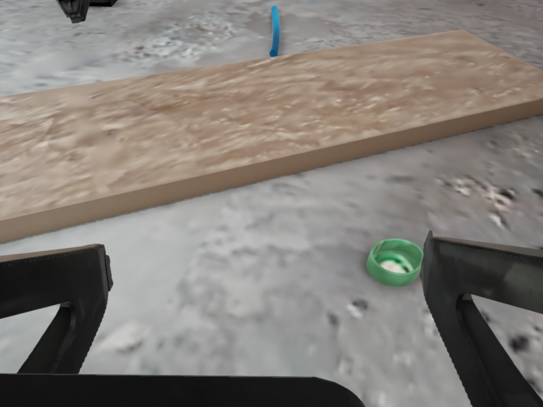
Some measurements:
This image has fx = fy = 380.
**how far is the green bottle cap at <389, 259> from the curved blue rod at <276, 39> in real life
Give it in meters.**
0.333

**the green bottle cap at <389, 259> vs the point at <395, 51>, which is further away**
point at <395, 51>

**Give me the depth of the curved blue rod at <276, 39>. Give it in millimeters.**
466

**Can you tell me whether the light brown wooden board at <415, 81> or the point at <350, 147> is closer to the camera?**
point at <350, 147>

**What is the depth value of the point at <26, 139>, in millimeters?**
293

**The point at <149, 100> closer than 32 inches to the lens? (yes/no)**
yes

